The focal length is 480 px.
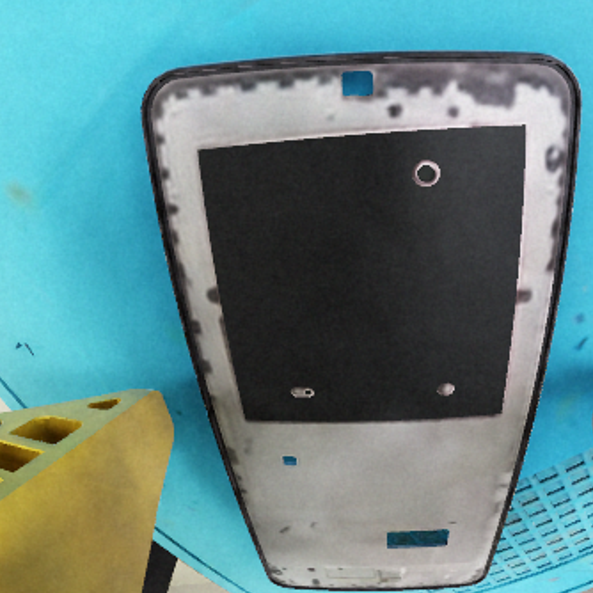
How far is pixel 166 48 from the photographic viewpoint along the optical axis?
0.08 metres

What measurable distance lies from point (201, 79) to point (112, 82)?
0.86 inches

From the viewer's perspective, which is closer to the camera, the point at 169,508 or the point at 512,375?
the point at 512,375

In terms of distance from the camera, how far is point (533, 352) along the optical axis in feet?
0.29

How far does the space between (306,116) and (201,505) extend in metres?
0.12

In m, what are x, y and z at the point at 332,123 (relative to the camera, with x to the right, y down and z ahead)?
(0.005, -0.027, 0.072)

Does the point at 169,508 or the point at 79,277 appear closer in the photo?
the point at 79,277

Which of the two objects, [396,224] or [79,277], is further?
[79,277]

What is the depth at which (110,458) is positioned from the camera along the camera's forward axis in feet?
0.27

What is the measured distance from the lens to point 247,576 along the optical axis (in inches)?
6.56

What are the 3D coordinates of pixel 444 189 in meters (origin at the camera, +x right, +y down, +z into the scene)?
(0.024, -0.017, 0.075)

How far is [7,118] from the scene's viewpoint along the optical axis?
0.09 meters

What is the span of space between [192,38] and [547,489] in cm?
14.7

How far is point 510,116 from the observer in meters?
0.07

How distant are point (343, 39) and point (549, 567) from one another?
18.7 centimetres

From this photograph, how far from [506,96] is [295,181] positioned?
37 millimetres

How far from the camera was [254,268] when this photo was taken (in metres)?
0.09

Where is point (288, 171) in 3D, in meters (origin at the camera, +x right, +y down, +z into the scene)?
(-0.001, -0.020, 0.077)

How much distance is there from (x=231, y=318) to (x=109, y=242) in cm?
3.1

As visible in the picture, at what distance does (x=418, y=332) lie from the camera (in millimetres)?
90

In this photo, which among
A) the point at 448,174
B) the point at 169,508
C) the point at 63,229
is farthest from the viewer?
the point at 169,508

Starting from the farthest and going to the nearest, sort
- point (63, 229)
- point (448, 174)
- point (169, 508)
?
point (169, 508), point (63, 229), point (448, 174)

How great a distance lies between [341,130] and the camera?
0.239 ft
